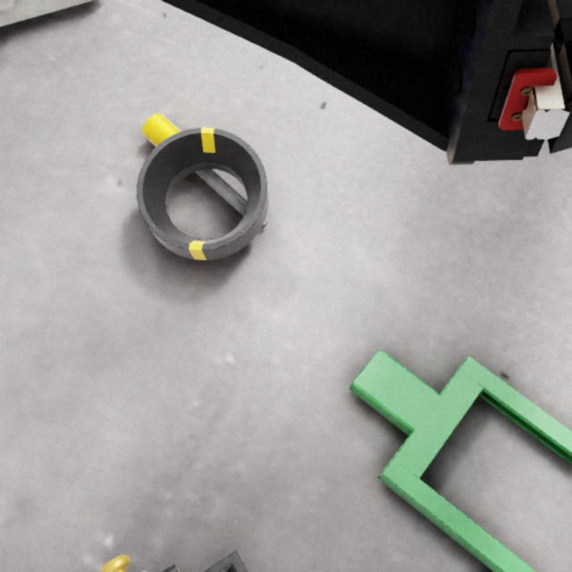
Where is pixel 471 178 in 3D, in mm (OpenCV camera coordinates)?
(101, -59, 384)

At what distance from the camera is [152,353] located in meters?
0.329

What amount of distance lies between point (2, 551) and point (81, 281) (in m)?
0.124

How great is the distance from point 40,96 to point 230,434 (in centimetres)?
21.6

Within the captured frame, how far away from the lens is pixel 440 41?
163 mm

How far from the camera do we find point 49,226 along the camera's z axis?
35.4 cm

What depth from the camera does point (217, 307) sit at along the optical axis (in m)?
0.341

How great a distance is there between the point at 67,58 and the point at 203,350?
0.194 meters

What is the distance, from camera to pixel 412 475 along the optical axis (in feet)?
0.989

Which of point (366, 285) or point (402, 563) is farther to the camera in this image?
point (366, 285)

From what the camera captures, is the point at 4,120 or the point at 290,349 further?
the point at 4,120

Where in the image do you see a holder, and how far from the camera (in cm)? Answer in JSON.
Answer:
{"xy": [441, 413], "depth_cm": 31.4}

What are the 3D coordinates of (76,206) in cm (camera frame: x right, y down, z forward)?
(-10.7, -4.0, 36.0)

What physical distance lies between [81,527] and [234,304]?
0.394 feet

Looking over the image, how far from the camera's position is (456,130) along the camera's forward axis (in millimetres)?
155

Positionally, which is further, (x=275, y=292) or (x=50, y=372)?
(x=275, y=292)

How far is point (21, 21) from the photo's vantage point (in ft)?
1.346

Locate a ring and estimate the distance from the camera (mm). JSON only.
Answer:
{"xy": [159, 175], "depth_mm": 344}

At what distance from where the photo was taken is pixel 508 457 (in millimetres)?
319

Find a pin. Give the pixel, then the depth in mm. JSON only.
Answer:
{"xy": [240, 205], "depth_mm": 357}
